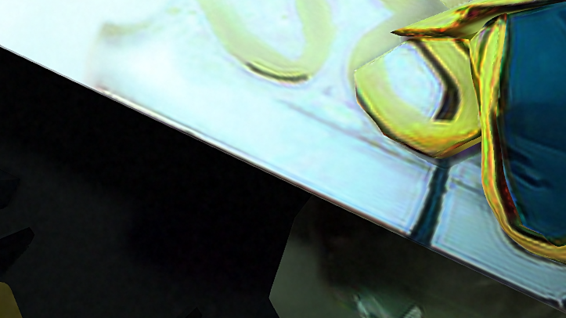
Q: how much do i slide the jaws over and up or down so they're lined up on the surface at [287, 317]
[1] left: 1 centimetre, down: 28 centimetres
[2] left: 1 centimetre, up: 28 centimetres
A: 1
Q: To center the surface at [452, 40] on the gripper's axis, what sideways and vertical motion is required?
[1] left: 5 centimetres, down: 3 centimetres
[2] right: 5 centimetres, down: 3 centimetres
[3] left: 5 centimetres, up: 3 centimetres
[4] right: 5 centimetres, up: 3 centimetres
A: 2
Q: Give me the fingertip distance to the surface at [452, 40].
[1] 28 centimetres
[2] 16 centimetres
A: 2
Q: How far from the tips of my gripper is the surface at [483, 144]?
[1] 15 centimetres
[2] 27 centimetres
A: 1
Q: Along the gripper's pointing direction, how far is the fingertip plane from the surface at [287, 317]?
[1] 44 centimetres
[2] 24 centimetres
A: 2
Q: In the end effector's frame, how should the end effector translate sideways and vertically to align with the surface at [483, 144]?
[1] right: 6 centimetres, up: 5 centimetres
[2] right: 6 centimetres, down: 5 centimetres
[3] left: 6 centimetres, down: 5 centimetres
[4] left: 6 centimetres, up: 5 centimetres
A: 2
